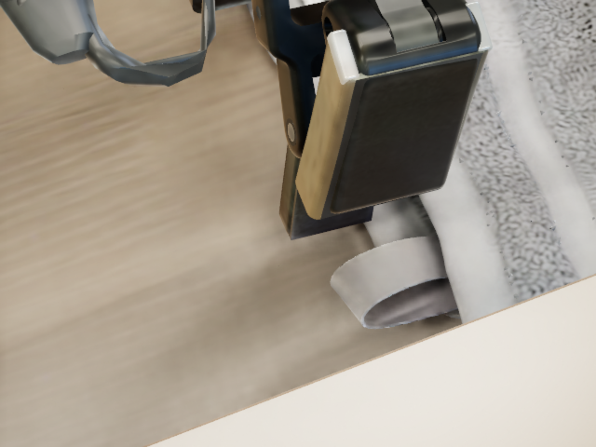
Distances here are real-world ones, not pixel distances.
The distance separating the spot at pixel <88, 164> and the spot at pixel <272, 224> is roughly 5 centimeters.
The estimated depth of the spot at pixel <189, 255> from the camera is 57 centimeters.
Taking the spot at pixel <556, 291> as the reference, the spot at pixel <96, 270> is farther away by 15 centimeters.
